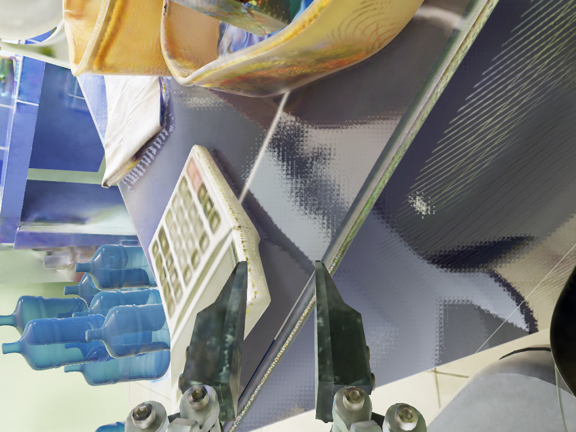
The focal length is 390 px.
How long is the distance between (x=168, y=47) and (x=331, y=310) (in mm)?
224

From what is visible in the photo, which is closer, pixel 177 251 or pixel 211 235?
pixel 211 235

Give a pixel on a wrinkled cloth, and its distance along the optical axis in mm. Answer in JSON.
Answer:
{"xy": [135, 103], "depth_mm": 443}

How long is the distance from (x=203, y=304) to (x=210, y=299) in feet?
0.04

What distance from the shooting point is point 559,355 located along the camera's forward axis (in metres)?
0.41

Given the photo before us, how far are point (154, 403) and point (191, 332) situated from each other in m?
0.17

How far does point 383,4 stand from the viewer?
0.16 metres

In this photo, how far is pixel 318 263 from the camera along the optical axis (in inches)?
6.15

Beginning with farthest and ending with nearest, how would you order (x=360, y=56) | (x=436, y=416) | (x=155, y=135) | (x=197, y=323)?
(x=436, y=416) → (x=155, y=135) → (x=360, y=56) → (x=197, y=323)

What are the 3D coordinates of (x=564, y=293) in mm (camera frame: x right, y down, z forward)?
(296, 83, 417)

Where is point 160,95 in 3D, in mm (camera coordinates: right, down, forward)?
(-134, -126, 407)

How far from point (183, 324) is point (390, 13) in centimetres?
23.7

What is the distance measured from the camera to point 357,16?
0.532 feet

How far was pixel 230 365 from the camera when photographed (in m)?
0.11

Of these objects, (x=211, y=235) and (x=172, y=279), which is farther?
(x=172, y=279)

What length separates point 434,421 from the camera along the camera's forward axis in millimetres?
785

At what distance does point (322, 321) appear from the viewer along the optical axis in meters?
0.12

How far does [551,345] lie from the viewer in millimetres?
422
